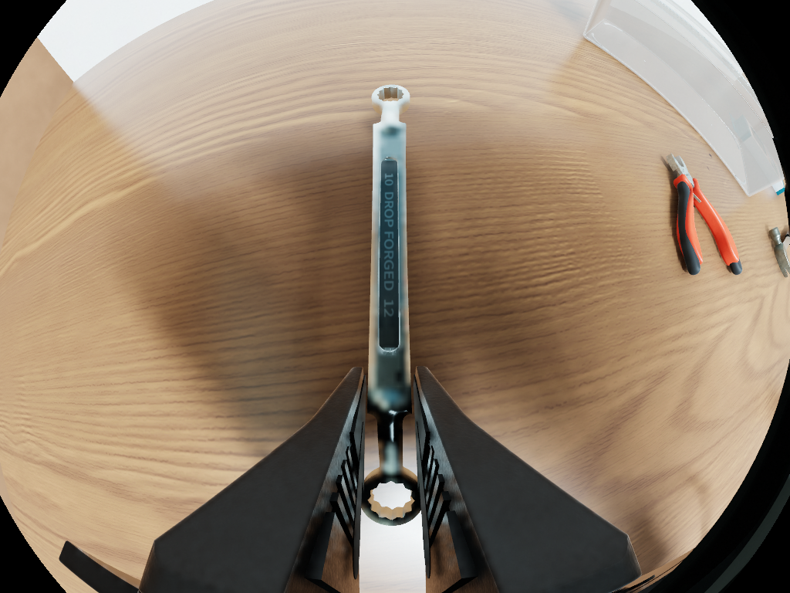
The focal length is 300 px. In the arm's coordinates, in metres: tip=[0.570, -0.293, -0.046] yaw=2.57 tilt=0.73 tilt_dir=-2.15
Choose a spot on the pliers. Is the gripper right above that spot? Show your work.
Pliers: at (691, 245)
Where the gripper would land: (389, 377)
Offset right in the image ≈ 0.203 m
Offset up in the image ≈ 0.067 m
Image right, in the arm's axes = (cos(yaw), sin(yaw)) = (cos(2.57), sin(2.57)) = (-0.841, 0.541)
Image up, in the arm's axes = (-sin(yaw), cos(yaw)) = (-0.541, -0.841)
Move = offset right × image right + offset up × image up = 0.203 × (-0.841, 0.541) + 0.067 × (-0.541, -0.841) = (-0.207, 0.053) m
Target = tip + move = (0.570, -0.293) + (-0.207, 0.053) = (0.363, -0.240) m
Distance to move = √((-0.207)² + 0.053²) = 0.214 m
Lined up (within 0.02 m)? 0.214 ≥ 0.02, so no
